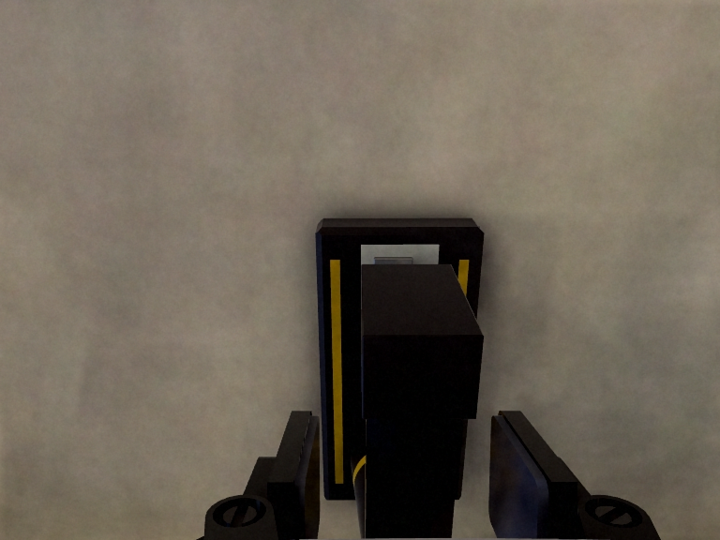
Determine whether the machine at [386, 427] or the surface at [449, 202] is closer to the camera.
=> the machine at [386, 427]
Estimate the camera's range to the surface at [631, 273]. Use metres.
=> around 0.182 m
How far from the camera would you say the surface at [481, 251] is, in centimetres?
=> around 16.5 cm
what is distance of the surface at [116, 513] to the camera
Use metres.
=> around 0.220 m
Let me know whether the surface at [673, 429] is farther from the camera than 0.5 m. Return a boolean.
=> false
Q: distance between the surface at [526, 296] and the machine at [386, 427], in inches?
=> around 3.5 in
